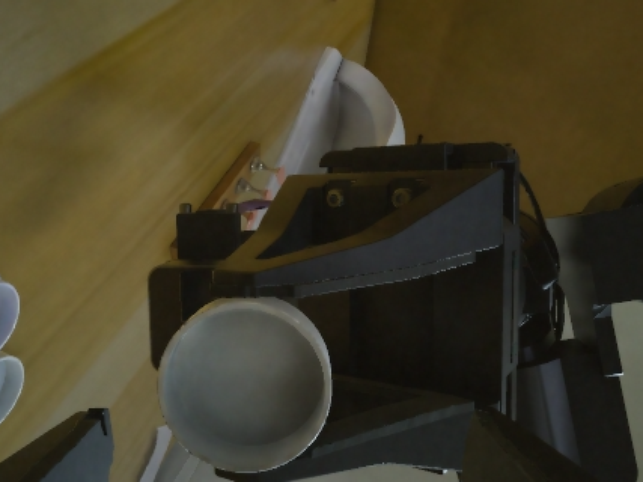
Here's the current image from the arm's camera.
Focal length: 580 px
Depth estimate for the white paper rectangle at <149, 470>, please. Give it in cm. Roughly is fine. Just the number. 43
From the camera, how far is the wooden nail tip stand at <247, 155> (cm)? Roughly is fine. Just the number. 41
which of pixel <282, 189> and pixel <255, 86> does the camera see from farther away pixel <255, 86>
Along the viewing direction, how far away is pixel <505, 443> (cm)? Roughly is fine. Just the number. 8
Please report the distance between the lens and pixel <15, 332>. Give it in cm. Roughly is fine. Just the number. 24
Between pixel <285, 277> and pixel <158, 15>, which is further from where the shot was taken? pixel <158, 15>
